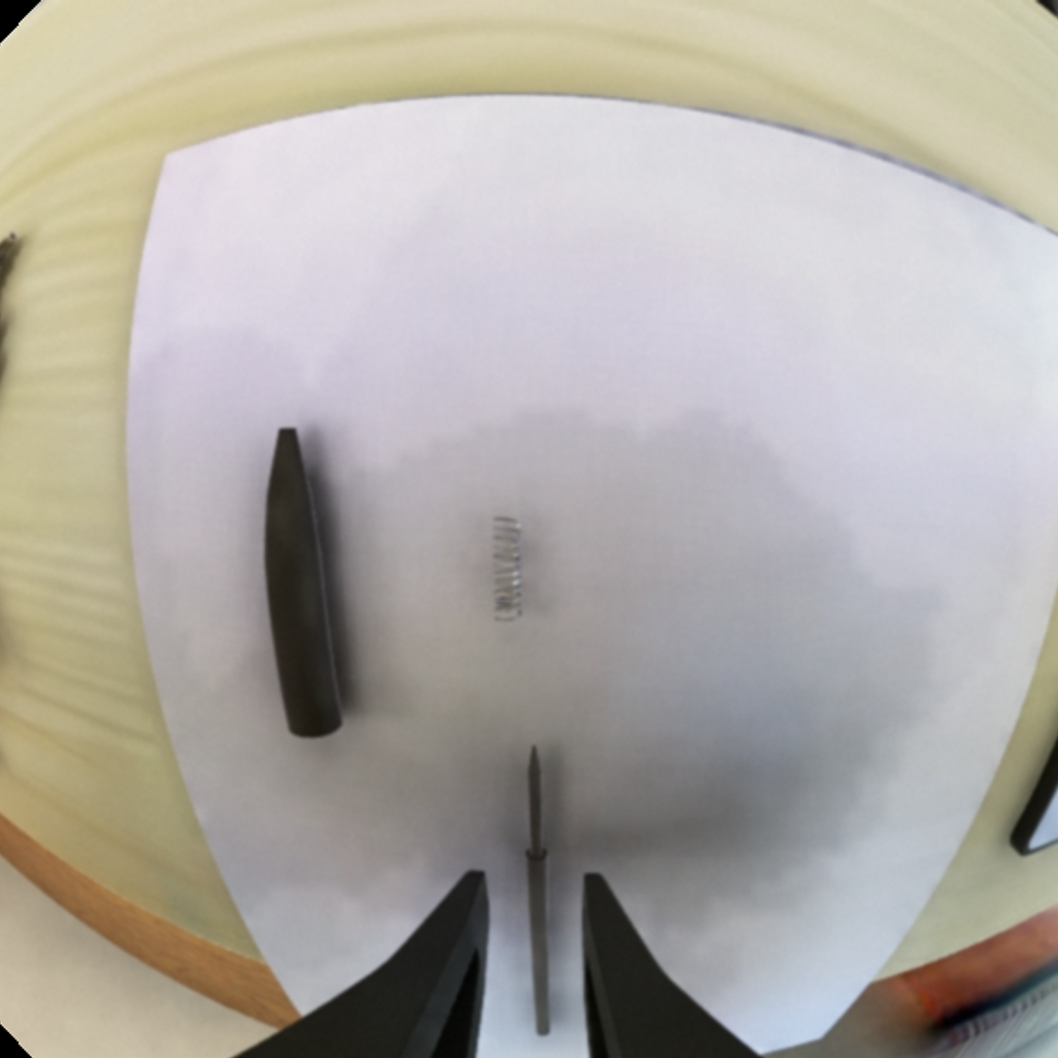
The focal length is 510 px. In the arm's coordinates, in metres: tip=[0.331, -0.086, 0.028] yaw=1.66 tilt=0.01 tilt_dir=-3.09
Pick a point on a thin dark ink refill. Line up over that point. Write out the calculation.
Thin dark ink refill: pixel (541, 1021)
Where the gripper would land: (536, 865)
Error right in the picture ≈ 0.001 m
Error up in the picture ≈ -0.072 m
Picture right, in the arm's axes = (cos(yaw), sin(yaw)) = (cos(1.66), sin(1.66)) = (-0.089, 0.996)
Picture up, in the arm's axes = (-sin(yaw), cos(yaw)) = (-0.996, -0.089)
Move = error right × picture right + error up × picture up = 0.001 × (-0.089, 0.996) + (-0.072) × (-0.996, -0.089) = (0.072, 0.007) m
New position = tip + move = (0.331, -0.086) + (0.072, 0.007) = (0.403, -0.079) m
Distance to move = √(0.072² + 0.007²) = 0.072 m
Lined up already (within 0.02 m)? 0.072 ≥ 0.02, so no
